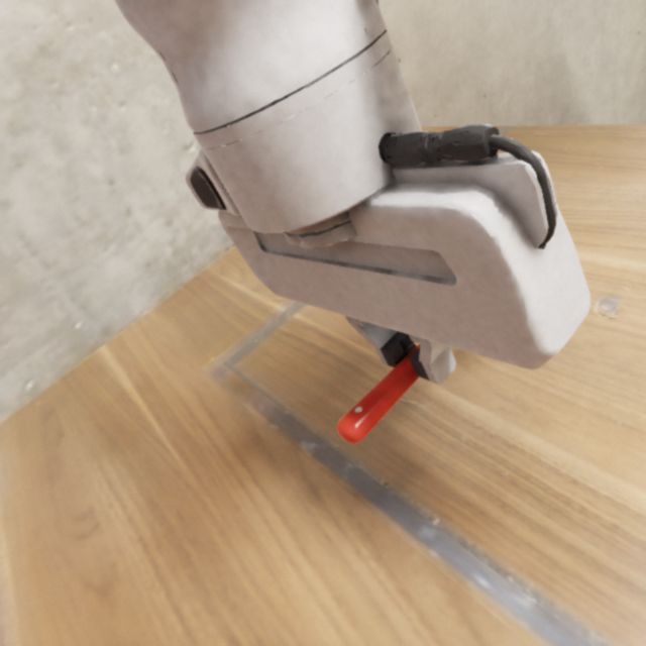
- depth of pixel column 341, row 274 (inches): 9.8
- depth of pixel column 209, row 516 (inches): 14.8
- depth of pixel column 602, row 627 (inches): 9.2
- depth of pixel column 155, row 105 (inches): 24.5
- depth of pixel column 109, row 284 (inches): 25.7
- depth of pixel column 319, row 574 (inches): 12.1
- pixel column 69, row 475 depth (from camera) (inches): 18.9
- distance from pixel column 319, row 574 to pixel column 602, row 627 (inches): 5.9
